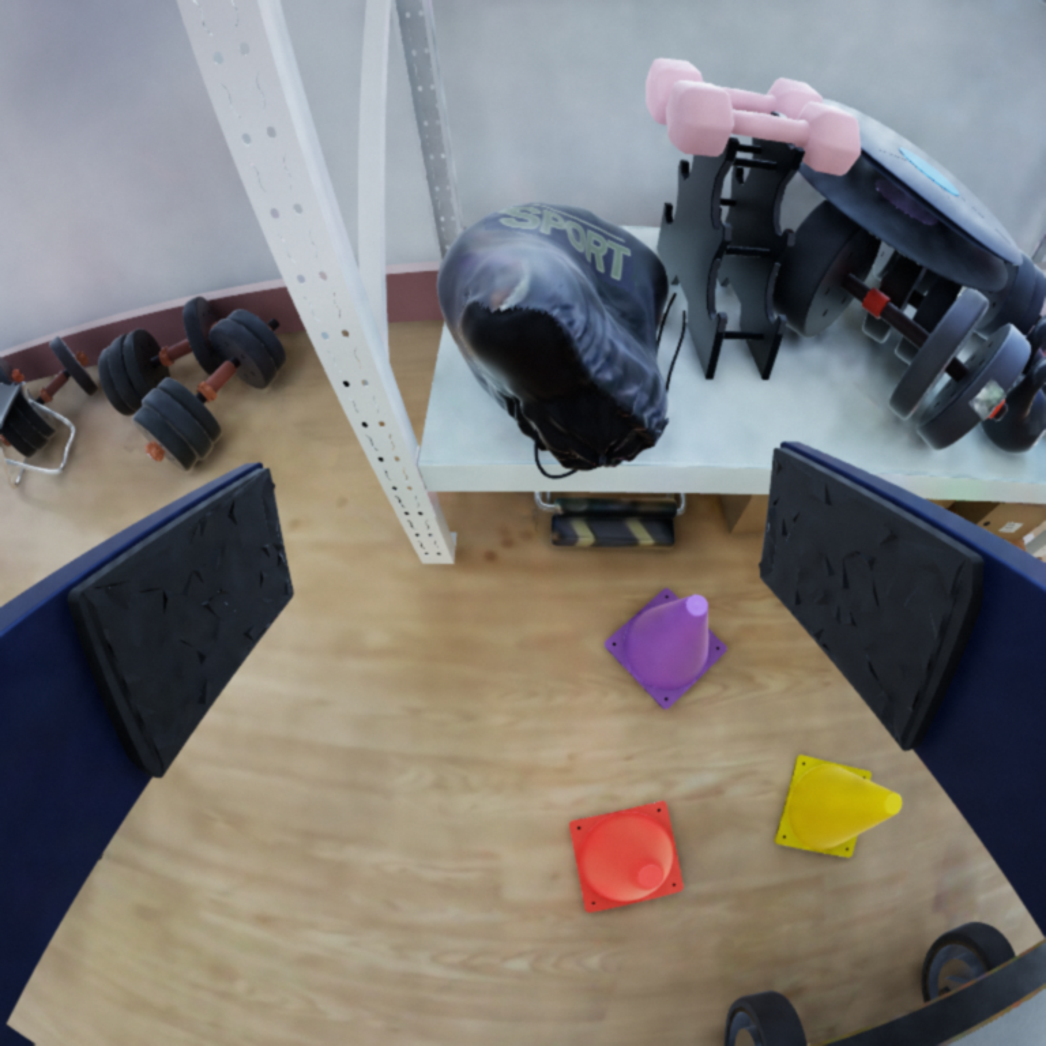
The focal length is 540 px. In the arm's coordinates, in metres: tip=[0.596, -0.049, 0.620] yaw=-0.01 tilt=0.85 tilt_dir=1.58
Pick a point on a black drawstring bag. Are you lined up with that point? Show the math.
Black drawstring bag: at (516, 324)
Going straight down, the gripper lands at: (546, 758)
Gap right in the picture ≈ -0.006 m
Gap up in the picture ≈ 0.272 m
Picture right, in the arm's axes = (cos(yaw), sin(yaw)) = (cos(-0.01), sin(-0.01)) = (1.000, -0.010)
Picture up, in the arm's axes = (-sin(yaw), cos(yaw)) = (0.010, 1.000)
Move = gap right · picture right + gap up · picture up = -0.006 · (1.000, -0.010) + 0.272 · (0.010, 1.000) = (-0.003, 0.272) m
Goal = tip + move = (0.596, -0.049) + (-0.003, 0.272) = (0.593, 0.223) m
Distance to move = √((-0.003)² + 0.272²) = 0.272 m
Lined up (within 0.02 m)? 0.272 ≥ 0.02, so no
